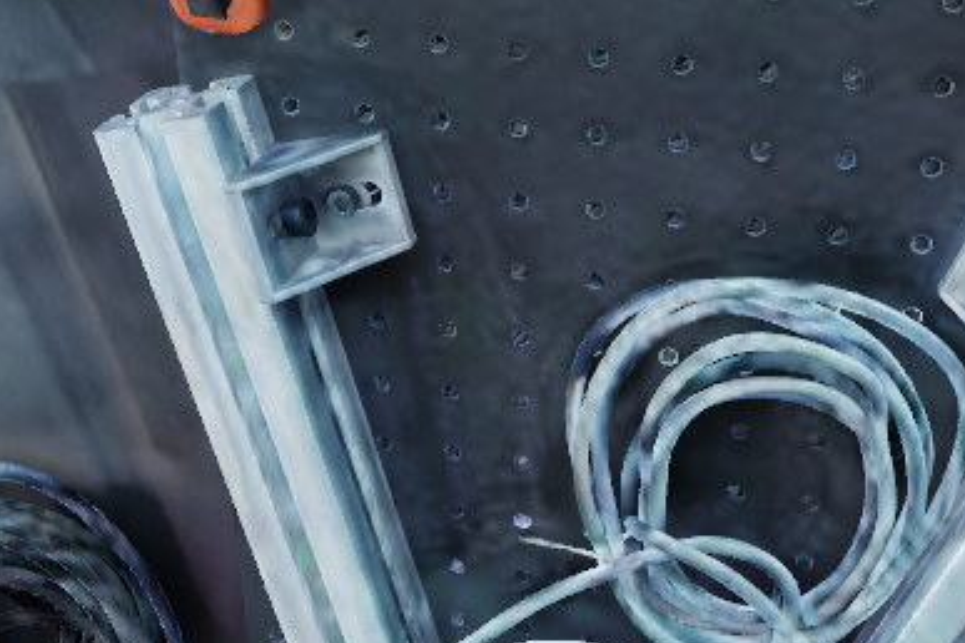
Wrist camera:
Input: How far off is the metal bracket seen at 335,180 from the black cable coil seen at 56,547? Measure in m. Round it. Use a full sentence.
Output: The real-world distance between the black cable coil seen at 56,547 and the metal bracket seen at 335,180 is approximately 0.21 metres.
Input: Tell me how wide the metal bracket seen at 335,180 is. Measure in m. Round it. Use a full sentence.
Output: The metal bracket seen at 335,180 is roughly 0.05 metres across.
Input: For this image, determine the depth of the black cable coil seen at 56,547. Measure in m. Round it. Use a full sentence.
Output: Seen from the camera, the black cable coil seen at 56,547 lies at a depth of 0.59 metres.
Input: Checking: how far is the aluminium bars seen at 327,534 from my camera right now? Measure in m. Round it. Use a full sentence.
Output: The estimated depth of the aluminium bars seen at 327,534 from the camera is 0.52 metres.
